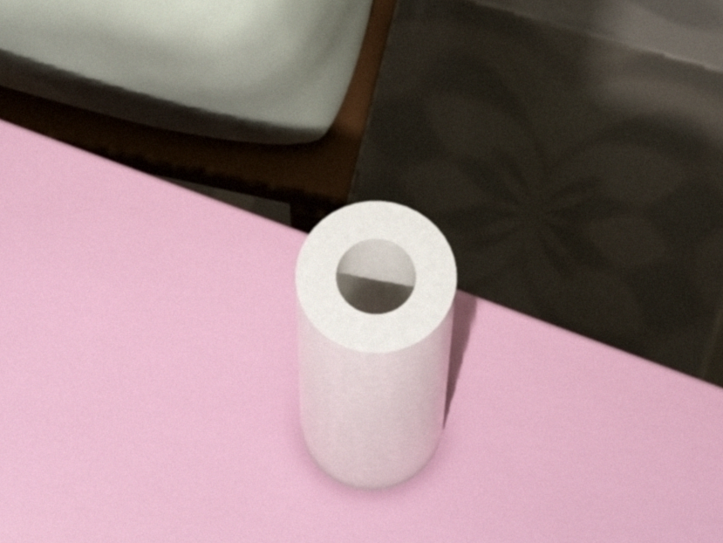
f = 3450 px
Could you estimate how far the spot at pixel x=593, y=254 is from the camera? 2.43 m
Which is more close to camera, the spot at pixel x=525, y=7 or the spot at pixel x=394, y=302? the spot at pixel x=394, y=302
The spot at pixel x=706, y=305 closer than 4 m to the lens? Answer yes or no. yes
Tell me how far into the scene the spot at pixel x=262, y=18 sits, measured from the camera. 1.79 m
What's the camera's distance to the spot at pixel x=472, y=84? 2.47 m
